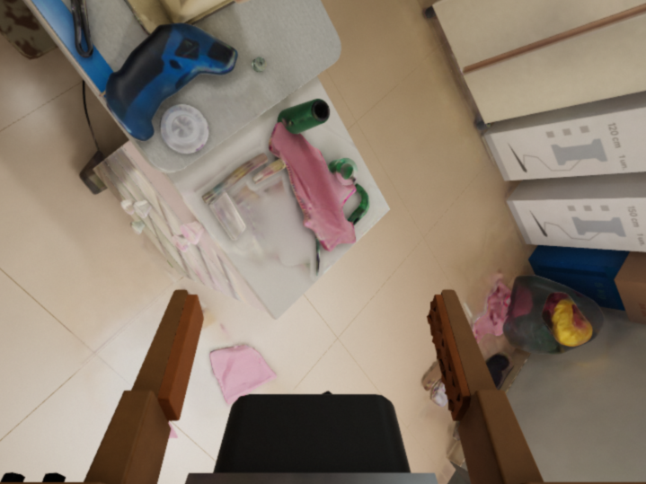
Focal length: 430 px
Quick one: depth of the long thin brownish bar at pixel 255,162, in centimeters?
about 71.4 cm
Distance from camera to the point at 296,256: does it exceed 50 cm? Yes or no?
yes
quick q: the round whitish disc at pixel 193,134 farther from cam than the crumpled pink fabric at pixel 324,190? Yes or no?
no
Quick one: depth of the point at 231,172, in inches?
about 27.5 in
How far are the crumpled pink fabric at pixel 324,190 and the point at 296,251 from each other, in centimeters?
about 12.1 cm
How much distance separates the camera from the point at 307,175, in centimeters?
about 75.6 cm
